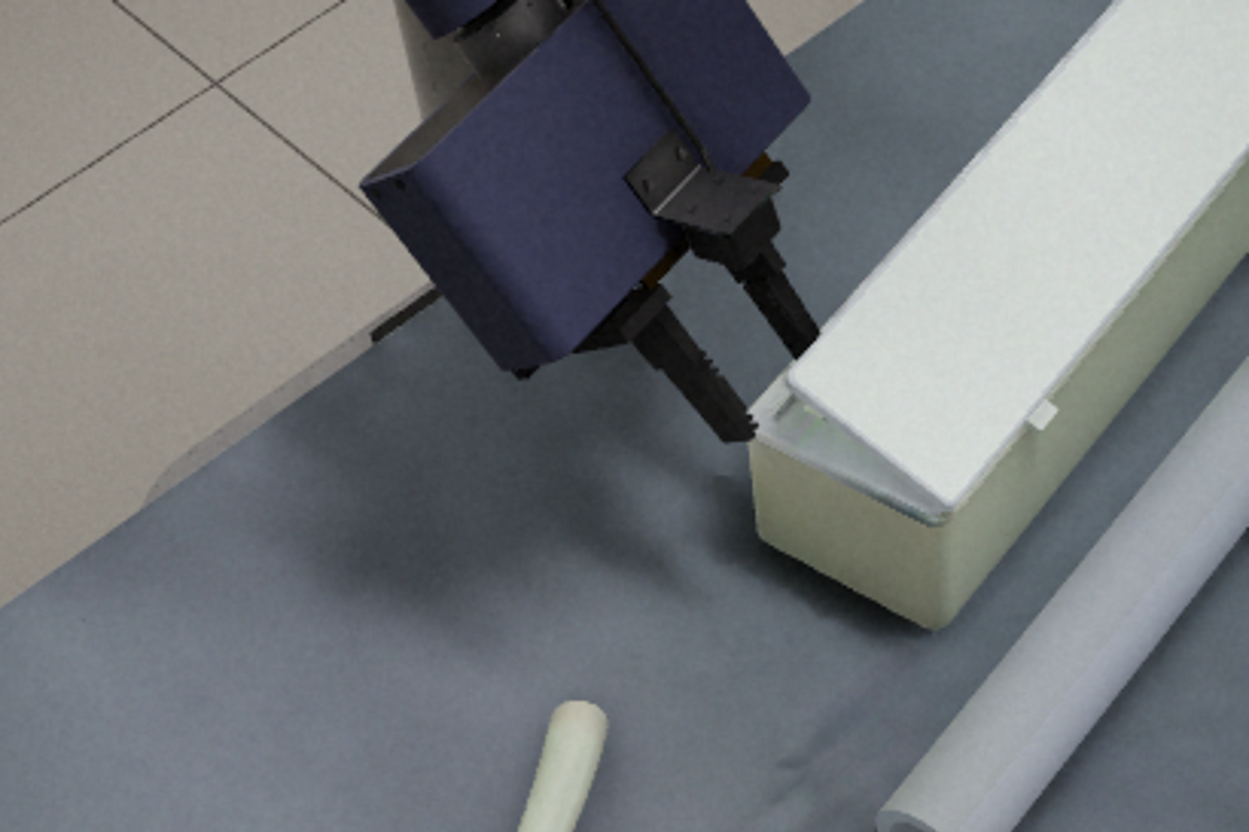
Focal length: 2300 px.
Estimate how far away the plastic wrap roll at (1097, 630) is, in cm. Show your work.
Physical size ≈ 3.9 cm
Opposite edges: (1054, 595), (1138, 664)
Size in the image = √((1138 - 1054)² + (664 - 595)²) = 109 px
Distance = focal length · physical size / size in the image = 2300 · 3.9 / 109 = 82.3 cm
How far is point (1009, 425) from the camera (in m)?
0.83
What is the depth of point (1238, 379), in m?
0.88
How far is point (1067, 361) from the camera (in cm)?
84.1
